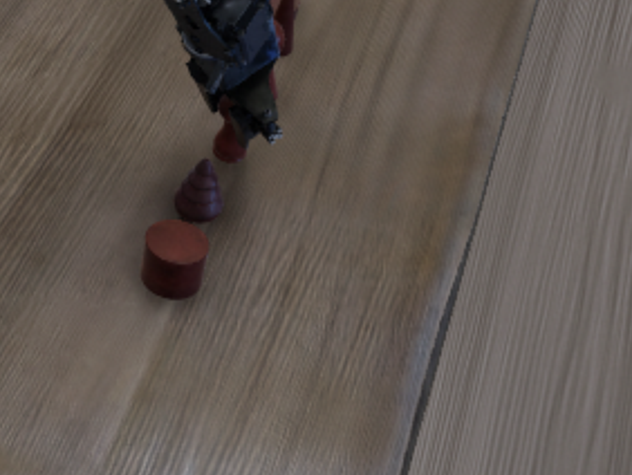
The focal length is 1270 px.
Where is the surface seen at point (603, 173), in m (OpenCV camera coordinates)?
(0.186, -0.041, 0.813)

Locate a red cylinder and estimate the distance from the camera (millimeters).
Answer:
[175,249], 822 millimeters

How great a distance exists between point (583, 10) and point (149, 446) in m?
0.435

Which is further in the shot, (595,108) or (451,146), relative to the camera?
(451,146)

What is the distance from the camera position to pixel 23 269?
84.0cm

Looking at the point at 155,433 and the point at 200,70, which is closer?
the point at 155,433

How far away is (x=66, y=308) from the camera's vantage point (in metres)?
0.828

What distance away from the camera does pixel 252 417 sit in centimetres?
80.4

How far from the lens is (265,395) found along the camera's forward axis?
816mm

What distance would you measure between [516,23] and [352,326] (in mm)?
364

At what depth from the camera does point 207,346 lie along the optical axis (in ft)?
2.723

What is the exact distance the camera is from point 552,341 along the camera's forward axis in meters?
0.722

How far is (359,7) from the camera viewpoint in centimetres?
105.9

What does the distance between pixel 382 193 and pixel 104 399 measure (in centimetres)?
26.4

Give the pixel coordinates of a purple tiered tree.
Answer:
[189, 198]

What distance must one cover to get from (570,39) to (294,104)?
219mm

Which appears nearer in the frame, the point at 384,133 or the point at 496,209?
the point at 496,209

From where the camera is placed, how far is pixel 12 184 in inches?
34.65

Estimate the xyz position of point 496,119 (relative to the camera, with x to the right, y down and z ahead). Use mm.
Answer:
(144, -94, 1008)
